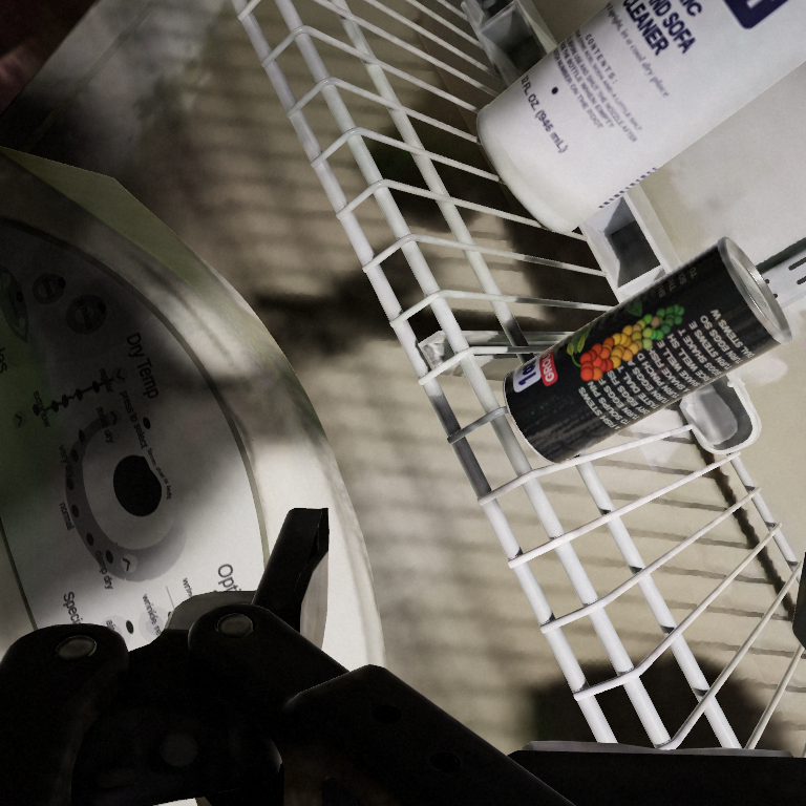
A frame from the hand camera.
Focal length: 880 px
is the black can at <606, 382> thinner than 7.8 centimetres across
Yes
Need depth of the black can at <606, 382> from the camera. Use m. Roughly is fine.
Approx. 0.30 metres
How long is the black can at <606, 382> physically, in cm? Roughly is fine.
Approx. 10 centimetres
